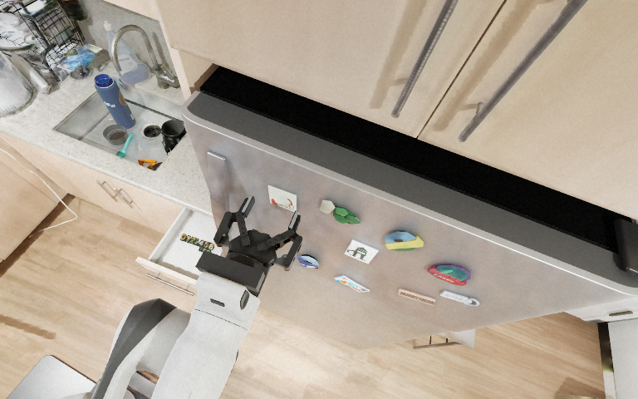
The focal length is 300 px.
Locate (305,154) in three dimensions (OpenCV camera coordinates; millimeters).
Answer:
(-21, -71, 470)

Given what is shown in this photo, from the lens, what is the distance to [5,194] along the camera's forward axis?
1626mm

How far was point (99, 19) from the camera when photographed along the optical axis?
1416mm

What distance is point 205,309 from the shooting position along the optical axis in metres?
0.42

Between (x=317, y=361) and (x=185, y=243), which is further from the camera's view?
(x=317, y=361)

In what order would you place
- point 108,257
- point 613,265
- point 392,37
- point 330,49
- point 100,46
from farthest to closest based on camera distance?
point 108,257 → point 100,46 → point 613,265 → point 330,49 → point 392,37

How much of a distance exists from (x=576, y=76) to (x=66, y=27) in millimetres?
1908

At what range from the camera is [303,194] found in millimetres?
528

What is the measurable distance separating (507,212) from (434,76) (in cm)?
25.3

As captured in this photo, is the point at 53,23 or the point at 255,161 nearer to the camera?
the point at 255,161

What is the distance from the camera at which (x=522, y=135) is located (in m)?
0.38

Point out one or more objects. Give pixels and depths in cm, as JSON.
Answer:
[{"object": "flat rectangular block", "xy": [277, 197], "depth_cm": 56.3}, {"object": "black container", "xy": [174, 129], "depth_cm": 149.1}, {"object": "black dish rack", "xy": [25, 12], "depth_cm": 122.8}]

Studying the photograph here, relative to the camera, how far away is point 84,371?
1639mm

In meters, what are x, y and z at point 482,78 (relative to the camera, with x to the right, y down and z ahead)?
(0.184, -0.136, 0.339)

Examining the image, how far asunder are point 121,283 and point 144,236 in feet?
1.05

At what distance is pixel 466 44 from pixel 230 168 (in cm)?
40.7

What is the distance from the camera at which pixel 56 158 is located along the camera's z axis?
146.1cm

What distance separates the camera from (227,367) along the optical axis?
1.339 feet
